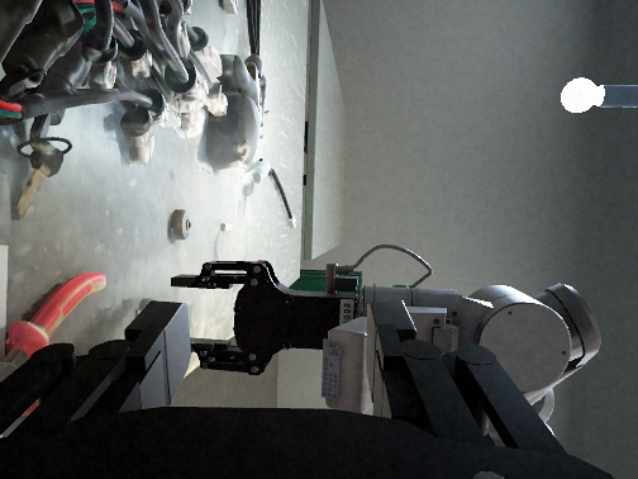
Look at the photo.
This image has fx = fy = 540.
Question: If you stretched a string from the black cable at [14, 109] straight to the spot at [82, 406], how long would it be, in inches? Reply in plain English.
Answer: The distance from the black cable at [14, 109] to the spot at [82, 406] is 7.9 inches.

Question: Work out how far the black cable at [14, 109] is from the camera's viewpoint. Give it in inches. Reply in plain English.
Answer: The distance between the lens and the black cable at [14, 109] is 9.4 inches.

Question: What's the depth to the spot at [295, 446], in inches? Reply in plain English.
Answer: From where the picture was taken, the spot at [295, 446] is about 2.6 inches away.

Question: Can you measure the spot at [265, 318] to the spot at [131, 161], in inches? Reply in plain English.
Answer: The estimated distance from the spot at [131, 161] to the spot at [265, 318] is 6.2 inches.

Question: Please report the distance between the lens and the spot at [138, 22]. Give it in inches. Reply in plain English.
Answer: From where the picture was taken, the spot at [138, 22] is about 14.6 inches away.

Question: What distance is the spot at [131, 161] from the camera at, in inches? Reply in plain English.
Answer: The range from the camera to the spot at [131, 161] is 16.2 inches.

